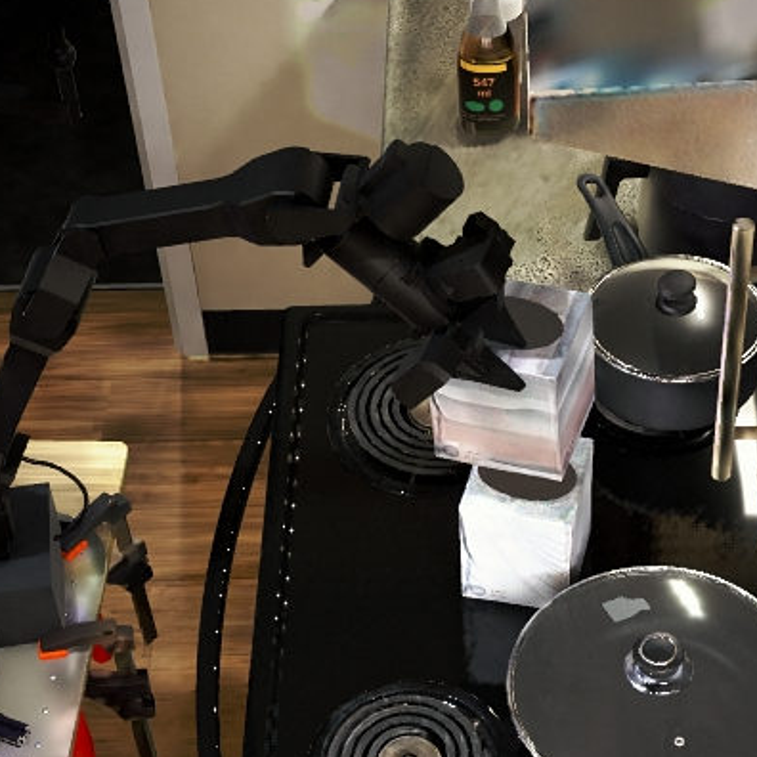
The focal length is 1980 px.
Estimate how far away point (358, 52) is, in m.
3.010
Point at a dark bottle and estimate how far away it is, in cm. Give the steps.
Position in the image: (476, 83)
Edge pixels: (457, 65), (518, 65)
Size in the image = 518 - 457 = 61 px
Physical size ≈ 7.5 cm
Distance = focal length * physical size / size in the image = 1980 * 7.5 / 61 = 243.4 cm
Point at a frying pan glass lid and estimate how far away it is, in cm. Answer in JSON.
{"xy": [648, 691], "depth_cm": 171.5}
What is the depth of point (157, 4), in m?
2.941
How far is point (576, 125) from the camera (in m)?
1.161
